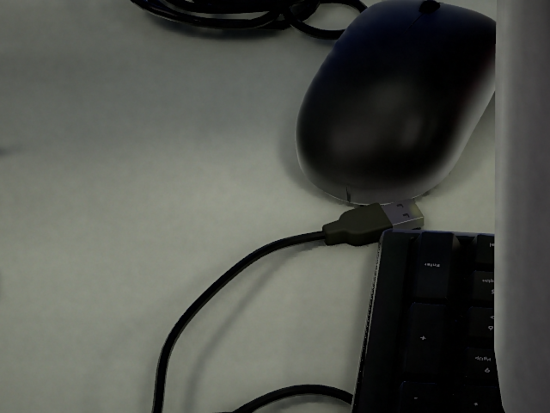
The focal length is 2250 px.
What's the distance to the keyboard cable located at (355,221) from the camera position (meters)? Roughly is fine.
0.81
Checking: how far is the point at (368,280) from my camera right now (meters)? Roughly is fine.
0.80
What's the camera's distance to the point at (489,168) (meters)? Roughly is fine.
0.84
